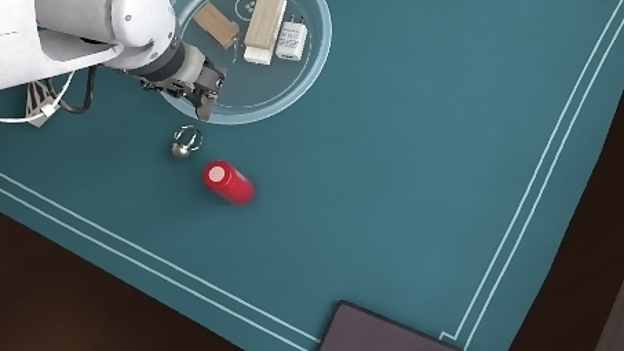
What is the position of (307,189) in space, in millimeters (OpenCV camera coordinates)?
(-2, 16, 962)

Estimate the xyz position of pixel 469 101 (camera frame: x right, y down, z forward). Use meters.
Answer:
(0.194, -0.091, 0.945)

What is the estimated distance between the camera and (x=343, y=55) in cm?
99.3

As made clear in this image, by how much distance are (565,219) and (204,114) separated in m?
0.429

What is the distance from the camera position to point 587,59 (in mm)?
930

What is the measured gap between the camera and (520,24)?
957mm

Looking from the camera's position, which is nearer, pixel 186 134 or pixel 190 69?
pixel 190 69

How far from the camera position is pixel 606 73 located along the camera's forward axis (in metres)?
0.921

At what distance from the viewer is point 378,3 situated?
39.43 inches

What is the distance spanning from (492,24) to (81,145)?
0.535m

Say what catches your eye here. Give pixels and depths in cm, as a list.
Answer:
- red cylindrical container (225,172): 89.2 cm
- light wooden block (266,21): 99.0 cm

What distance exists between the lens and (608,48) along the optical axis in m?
0.928

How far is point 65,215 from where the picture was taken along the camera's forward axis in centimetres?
102.0

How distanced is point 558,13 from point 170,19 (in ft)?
1.644

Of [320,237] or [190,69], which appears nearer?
[190,69]

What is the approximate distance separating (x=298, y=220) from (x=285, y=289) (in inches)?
3.19

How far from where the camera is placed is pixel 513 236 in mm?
899

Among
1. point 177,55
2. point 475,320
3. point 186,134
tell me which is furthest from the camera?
point 186,134
